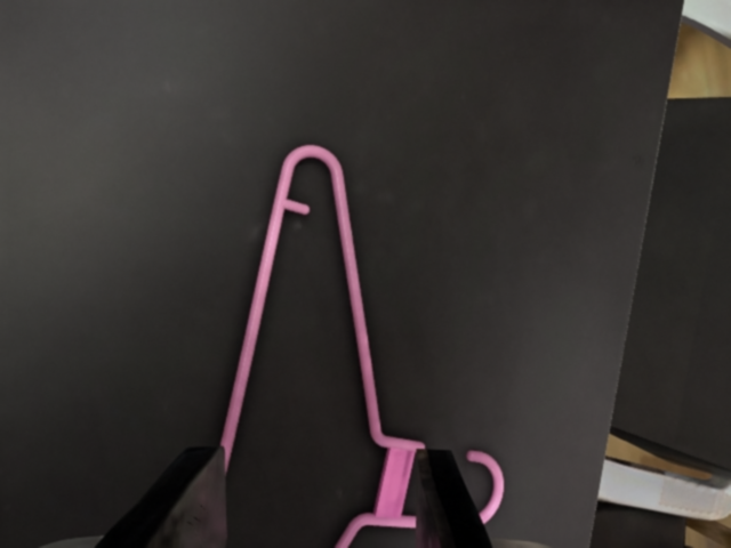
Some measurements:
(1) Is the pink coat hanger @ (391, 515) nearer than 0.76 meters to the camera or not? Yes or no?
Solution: Yes
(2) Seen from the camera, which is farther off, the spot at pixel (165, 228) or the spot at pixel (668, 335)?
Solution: The spot at pixel (668, 335)
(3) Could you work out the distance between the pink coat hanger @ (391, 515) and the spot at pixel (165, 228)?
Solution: Roughly 0.225 meters
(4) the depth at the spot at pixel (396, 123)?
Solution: Roughly 0.308 meters
